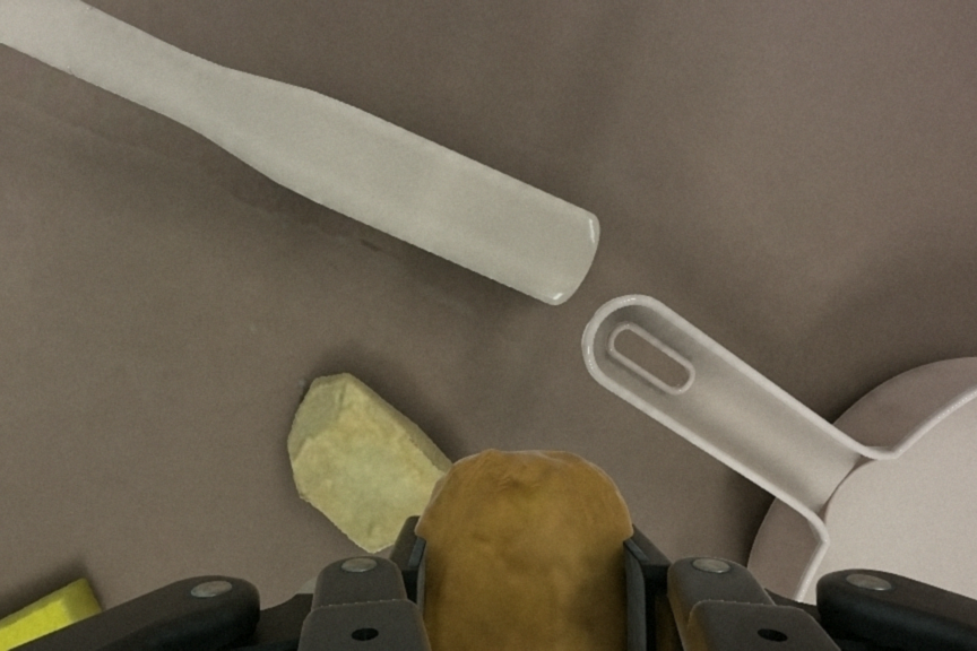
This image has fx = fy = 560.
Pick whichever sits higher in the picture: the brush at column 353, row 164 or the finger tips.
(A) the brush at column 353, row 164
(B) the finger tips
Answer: A
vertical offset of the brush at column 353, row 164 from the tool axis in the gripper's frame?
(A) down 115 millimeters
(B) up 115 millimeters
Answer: B
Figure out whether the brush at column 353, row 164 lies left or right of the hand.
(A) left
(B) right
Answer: A
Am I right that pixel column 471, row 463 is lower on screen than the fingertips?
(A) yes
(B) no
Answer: B
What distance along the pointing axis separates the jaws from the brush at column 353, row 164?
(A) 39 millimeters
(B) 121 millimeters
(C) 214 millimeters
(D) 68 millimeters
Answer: D
